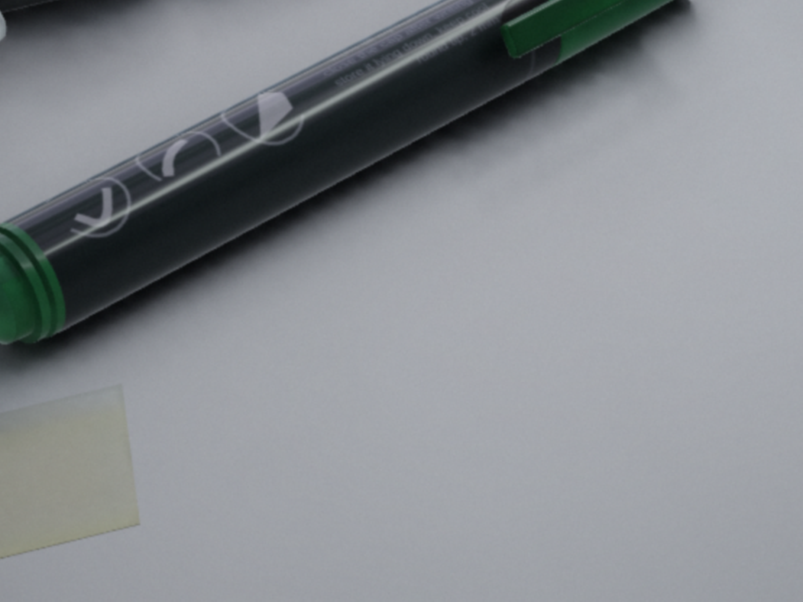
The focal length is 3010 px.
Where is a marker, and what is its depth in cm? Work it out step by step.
Location: (213, 159)
Edge pixels: (230, 105), (285, 211)
Apparent span = √((285 - 230)² + (211 - 105)²) = 119 px
True span ≈ 1.6 cm
Distance = focal length · true span / apparent span = 3010 · 1.6 / 119 = 40.5 cm
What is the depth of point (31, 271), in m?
0.379
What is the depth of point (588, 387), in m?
0.375
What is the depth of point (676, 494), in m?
0.357
